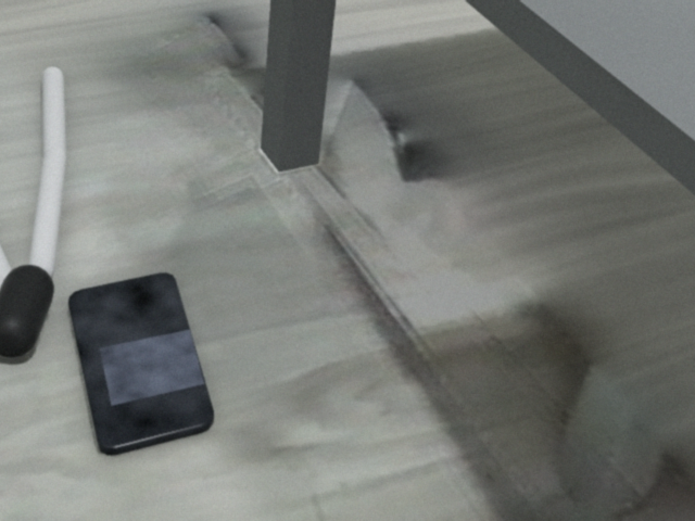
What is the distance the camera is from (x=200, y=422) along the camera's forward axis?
0.776 m

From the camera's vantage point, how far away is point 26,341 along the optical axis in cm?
79.8

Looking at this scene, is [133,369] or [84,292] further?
[84,292]

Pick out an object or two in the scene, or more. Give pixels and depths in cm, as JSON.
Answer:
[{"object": "black phone", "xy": [162, 397], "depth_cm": 79.0}]

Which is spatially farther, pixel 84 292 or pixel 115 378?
pixel 84 292

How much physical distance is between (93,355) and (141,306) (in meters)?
0.061

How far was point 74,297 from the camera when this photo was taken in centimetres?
85.9

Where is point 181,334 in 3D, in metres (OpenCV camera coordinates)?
(-0.122, 0.055, 0.840)

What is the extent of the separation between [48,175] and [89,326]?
0.179m

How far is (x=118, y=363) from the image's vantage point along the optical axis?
0.811m

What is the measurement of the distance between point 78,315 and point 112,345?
4.2 centimetres

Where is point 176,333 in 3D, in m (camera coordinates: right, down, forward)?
(-0.126, 0.054, 0.840)

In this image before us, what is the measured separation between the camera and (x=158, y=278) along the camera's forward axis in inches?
34.89

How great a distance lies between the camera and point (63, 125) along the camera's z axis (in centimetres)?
102.4

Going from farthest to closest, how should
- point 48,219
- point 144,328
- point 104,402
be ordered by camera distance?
1. point 48,219
2. point 144,328
3. point 104,402

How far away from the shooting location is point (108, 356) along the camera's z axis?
0.815 m

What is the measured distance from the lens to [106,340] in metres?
0.828

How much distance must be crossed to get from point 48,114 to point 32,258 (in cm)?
20.2
